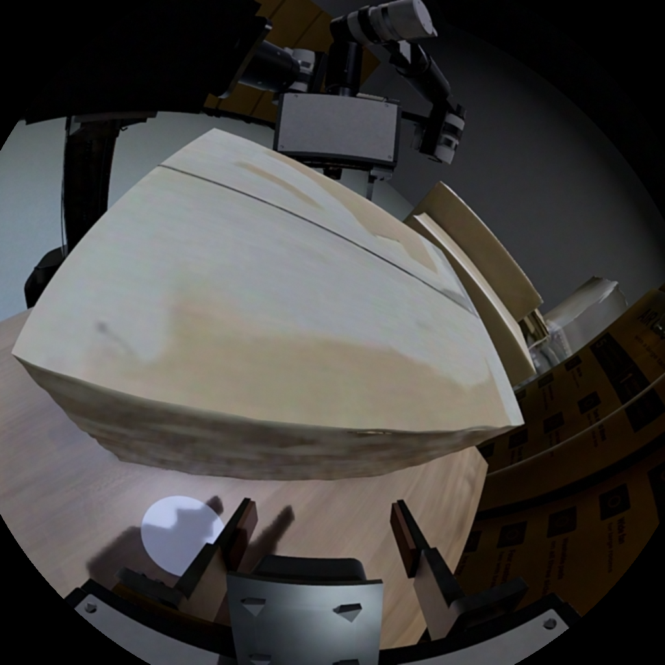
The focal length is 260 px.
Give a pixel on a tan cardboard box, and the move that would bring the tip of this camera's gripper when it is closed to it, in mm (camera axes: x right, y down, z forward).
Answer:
(214,324), offset (-29, -103, -50)

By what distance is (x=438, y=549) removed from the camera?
263 millimetres

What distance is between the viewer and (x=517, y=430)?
0.584 meters

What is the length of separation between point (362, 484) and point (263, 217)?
0.293 meters

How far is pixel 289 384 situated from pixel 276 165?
0.563 feet

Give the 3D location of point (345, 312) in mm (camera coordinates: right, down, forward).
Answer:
(5, -8, 108)

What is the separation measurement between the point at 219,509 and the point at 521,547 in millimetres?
541

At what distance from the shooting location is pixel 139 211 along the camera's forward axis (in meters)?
0.073

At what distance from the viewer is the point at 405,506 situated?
113 mm

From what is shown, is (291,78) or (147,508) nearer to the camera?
(147,508)

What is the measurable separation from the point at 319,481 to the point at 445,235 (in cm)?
72.4

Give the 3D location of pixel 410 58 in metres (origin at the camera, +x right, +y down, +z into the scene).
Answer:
(0.113, -0.398, 0.214)

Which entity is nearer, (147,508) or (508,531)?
(147,508)

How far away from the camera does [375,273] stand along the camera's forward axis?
14.5 centimetres

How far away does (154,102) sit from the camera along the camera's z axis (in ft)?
0.780

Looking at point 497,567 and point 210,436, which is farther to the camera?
point 497,567

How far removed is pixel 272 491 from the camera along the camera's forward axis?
217 mm

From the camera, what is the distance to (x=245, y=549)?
91mm
